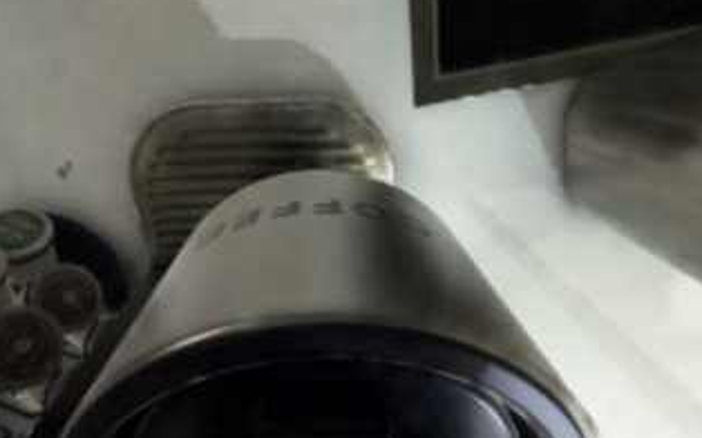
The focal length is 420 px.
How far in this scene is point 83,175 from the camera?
1.106ft

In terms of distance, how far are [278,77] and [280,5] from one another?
0.04 meters

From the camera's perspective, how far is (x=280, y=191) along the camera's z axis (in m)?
0.13

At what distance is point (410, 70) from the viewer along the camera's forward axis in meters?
0.34

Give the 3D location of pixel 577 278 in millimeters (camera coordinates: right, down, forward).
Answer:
(208, 63, 413)

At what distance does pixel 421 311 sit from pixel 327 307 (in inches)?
0.63

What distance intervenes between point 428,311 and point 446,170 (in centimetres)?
30.6

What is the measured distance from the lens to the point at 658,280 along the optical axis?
1.382 feet

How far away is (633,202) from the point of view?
29.3 cm

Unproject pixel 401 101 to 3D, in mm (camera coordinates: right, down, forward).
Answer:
(33, -82, 345)

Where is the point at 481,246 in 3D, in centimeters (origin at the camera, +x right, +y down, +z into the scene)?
(11.3, 3.2, 39.3)

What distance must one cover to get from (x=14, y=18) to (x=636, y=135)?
415 millimetres

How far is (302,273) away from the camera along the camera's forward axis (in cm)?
7.6

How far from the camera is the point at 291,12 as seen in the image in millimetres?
318

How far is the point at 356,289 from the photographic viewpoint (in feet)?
0.23

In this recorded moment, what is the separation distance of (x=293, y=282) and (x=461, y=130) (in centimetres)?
30.8

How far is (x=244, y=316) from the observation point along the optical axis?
6.4 cm
